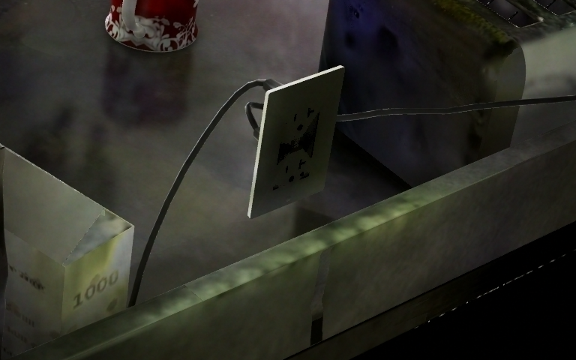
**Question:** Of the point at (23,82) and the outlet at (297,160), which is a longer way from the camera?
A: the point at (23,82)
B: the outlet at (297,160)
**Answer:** A

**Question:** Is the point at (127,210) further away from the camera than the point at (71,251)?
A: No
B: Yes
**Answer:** B

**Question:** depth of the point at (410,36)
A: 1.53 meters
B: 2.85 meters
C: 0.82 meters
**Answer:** A

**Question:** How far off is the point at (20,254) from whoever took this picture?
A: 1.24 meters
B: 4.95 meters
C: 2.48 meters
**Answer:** A

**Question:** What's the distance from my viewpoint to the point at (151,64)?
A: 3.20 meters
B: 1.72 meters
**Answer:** B

